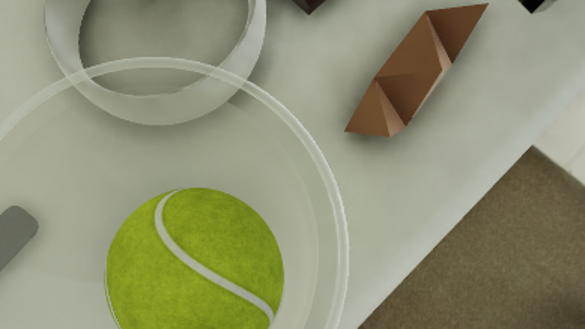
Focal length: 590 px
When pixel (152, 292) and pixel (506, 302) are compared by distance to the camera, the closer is pixel (152, 292).
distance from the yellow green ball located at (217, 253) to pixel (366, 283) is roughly 0.082 m
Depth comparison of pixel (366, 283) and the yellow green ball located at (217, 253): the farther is pixel (366, 283).
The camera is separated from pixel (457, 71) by 0.257 m.
